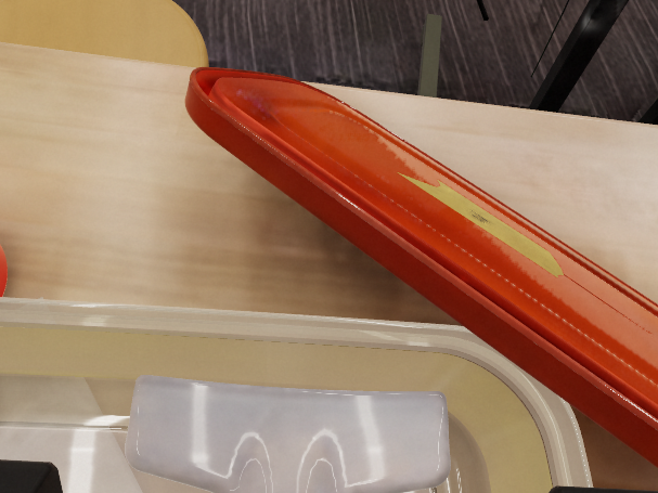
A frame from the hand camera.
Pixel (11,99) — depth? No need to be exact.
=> The distance between the lens and pixel (11,99) is 0.28 m.
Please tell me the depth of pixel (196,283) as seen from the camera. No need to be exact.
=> The z-distance from the camera to pixel (196,283) is 0.24 m.
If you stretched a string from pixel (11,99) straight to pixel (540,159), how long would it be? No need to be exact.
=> Measured in 3D, the distance from pixel (11,99) to pixel (540,159) is 0.26 m.
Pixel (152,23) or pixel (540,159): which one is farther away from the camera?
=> When pixel (152,23) and pixel (540,159) are compared by camera distance, the farther is pixel (152,23).
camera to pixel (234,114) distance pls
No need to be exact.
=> Looking through the camera, pixel (234,114) is about 0.19 m away.
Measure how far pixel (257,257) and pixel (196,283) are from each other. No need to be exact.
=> Taking depth into account, pixel (257,257) and pixel (196,283) are 0.03 m apart.
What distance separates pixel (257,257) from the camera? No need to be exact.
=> The distance between the lens and pixel (257,257) is 0.25 m.
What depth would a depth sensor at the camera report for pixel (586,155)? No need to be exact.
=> The depth of pixel (586,155) is 0.29 m.
